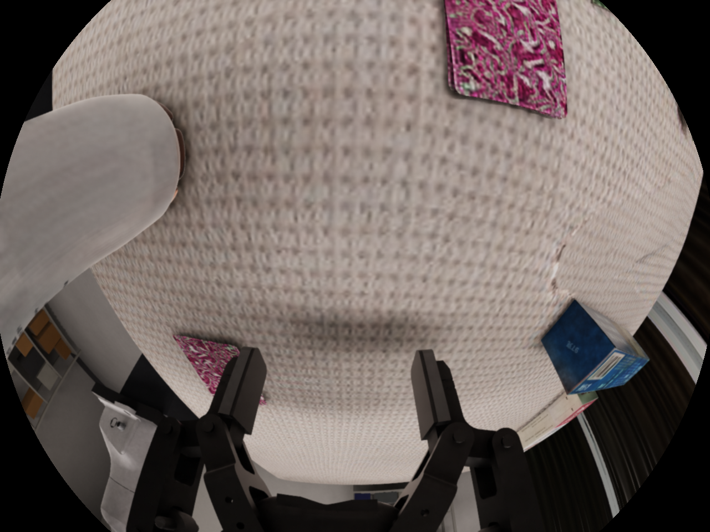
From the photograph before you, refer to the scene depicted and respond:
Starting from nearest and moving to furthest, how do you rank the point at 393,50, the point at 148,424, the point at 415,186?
the point at 393,50, the point at 415,186, the point at 148,424

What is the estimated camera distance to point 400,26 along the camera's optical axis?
5.9 centimetres

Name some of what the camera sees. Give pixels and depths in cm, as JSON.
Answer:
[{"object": "blue box", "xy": [578, 342], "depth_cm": 11.4}]

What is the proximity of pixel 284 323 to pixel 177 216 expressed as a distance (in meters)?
0.082

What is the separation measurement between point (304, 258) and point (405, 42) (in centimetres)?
10.0

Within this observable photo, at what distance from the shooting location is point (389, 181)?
0.093 metres

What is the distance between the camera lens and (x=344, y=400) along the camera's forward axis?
0.611 ft

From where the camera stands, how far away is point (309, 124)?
3.18 inches

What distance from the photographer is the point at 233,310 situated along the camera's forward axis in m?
0.130

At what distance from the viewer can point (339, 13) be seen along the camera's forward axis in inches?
2.20

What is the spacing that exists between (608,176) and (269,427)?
0.372 m

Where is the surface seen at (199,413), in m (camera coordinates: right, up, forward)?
(-0.195, -0.185, 0.232)

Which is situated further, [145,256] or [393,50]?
[145,256]

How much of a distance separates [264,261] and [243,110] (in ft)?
0.224

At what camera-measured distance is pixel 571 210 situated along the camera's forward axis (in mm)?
96

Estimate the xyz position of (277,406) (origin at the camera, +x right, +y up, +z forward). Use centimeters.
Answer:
(-7.2, -13.0, 19.7)

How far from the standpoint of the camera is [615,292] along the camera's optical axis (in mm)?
130

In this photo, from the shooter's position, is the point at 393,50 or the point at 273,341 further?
the point at 273,341
